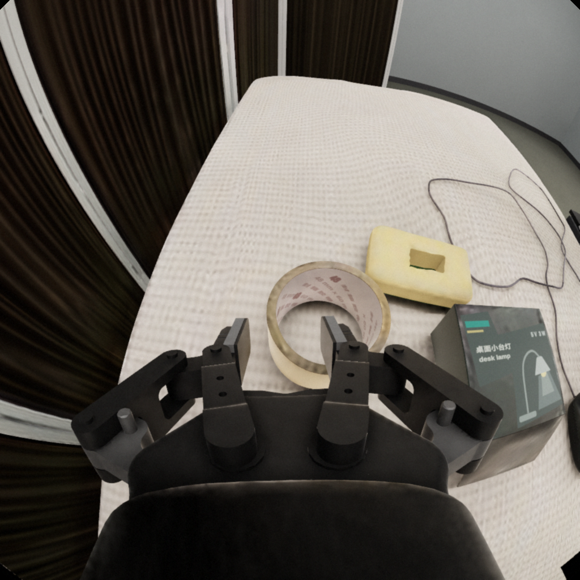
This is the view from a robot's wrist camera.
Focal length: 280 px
Q: Estimate depth: the yellow sponge at (423, 281).
A: 0.236m
Q: What's the distance to the yellow tape roll at (307, 288) from the camera position?
A: 0.234m
Q: Is it the point at (243, 99) or the point at (493, 214) that's closer to the camera?
A: the point at (493, 214)
Q: What's the camera depth reading for the point at (75, 268)?
A: 0.461m
Q: So how far away from us is the point at (171, 278) in this picture?
A: 0.270m
